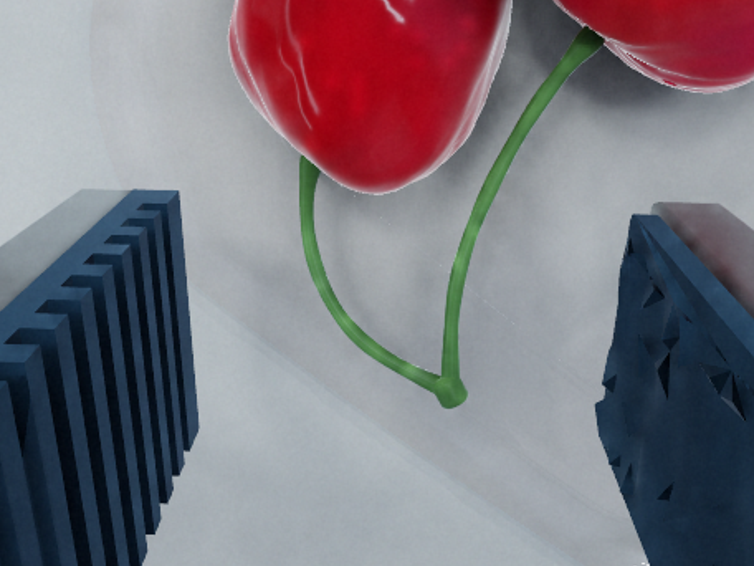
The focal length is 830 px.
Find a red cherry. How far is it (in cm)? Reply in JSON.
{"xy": [343, 30], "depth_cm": 7.8}
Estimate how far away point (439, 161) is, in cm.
8.8
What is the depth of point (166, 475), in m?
0.07
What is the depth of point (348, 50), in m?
0.08
